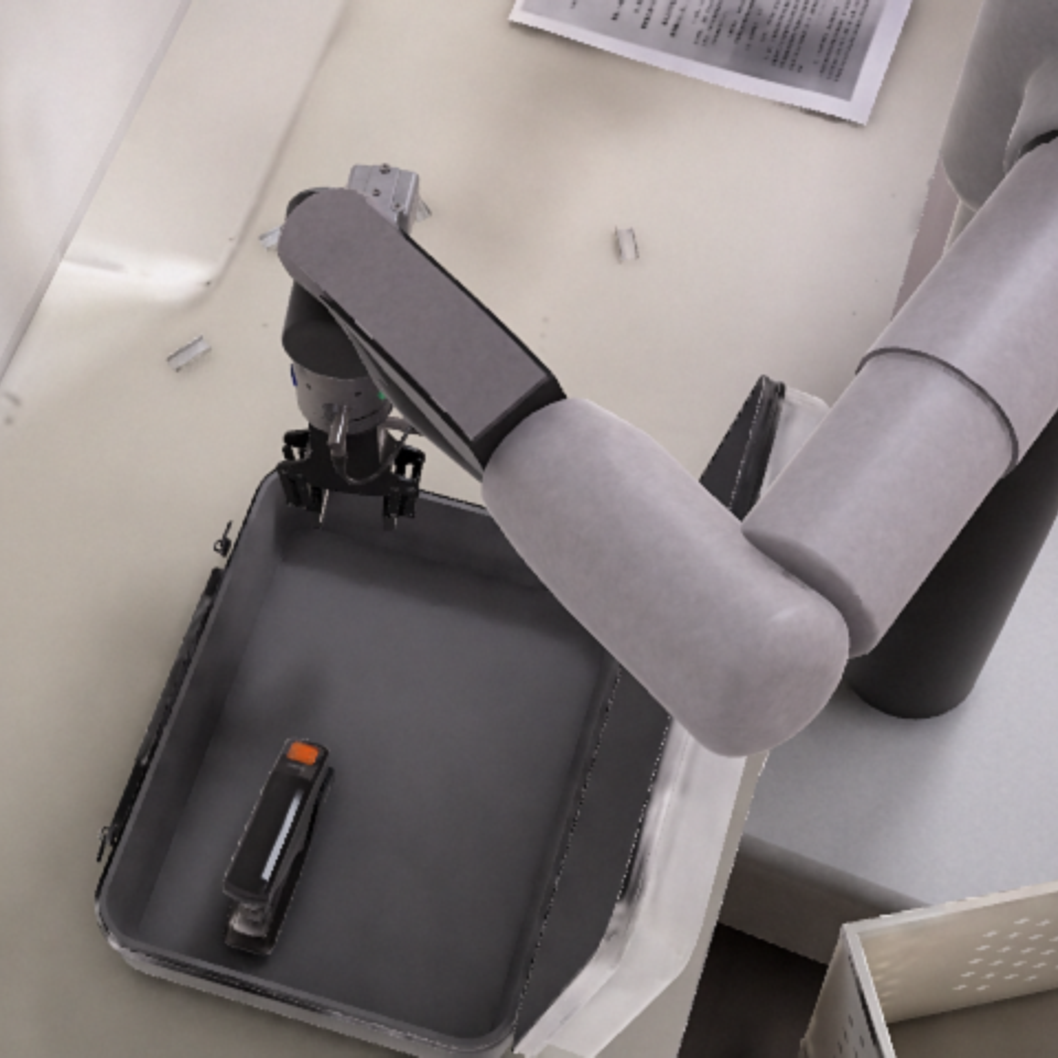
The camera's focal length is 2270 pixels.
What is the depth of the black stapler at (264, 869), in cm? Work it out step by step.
Real span ≈ 13.8 cm
Edges: (236, 947), (311, 740)
Span in the image = √((311 - 236)² + (947 - 740)²) = 220 px
Distance from the camera = focal length · real span / span in the image = 2270 · 13.8 / 220 = 142.4 cm
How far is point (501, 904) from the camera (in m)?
1.45
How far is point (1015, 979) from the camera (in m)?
1.66
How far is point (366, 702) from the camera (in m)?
1.52
